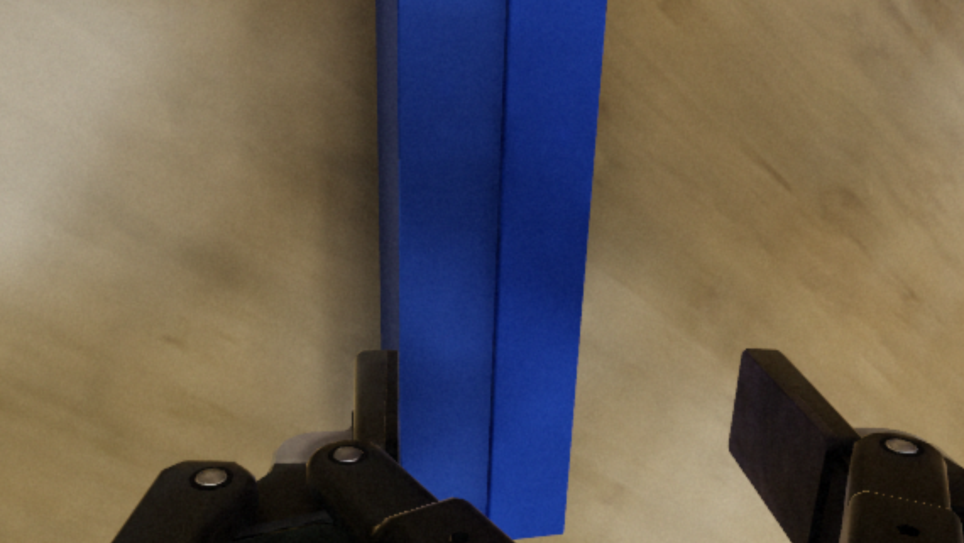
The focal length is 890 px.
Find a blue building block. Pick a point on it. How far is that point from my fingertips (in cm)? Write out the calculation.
Where the fingertips would meet: at (563, 387), depth: about 17.7 cm
Blue building block: at (482, 208), depth: about 18.0 cm
Forward = object depth - fingertip depth = 18.0 - 17.7 = 0.3 cm
Right of the fingertips: about -1.6 cm
Down from the fingertips: about -3.6 cm
Straight-line distance = sqrt(forward^2 + right^2 + down^2) = sqrt(0.3^2 + (-1.6)^2 + (-3.6)^2) = 4.0 cm
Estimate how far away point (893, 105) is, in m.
0.244
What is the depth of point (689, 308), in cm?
24.6
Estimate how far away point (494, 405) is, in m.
0.196
